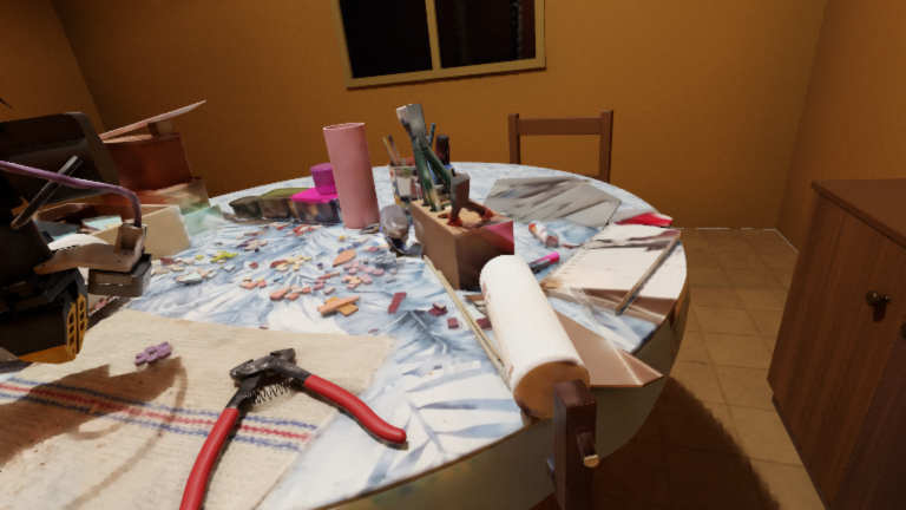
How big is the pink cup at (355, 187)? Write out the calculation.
Physical size ≈ 20.2 cm
Opposite edges: (343, 124), (364, 228)
Size in the image = √((364 - 343)² + (228 - 124)²) = 106 px
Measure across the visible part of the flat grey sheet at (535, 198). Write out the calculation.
Physical size ≈ 27.8 cm
Opposite edges: (488, 193), (617, 207)
Size in the image = √((617 - 488)² + (207 - 193)²) = 130 px
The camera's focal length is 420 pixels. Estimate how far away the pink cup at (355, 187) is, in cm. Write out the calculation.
Depth = focal length · physical size / size in the image = 420 · 20.2 / 106 = 80.0 cm
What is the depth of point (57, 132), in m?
0.348
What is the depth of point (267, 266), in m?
0.690
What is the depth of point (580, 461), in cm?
29.8
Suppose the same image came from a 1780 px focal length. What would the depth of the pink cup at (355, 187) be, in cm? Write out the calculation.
Depth = focal length · physical size / size in the image = 1780 · 20.2 / 106 = 339.2 cm
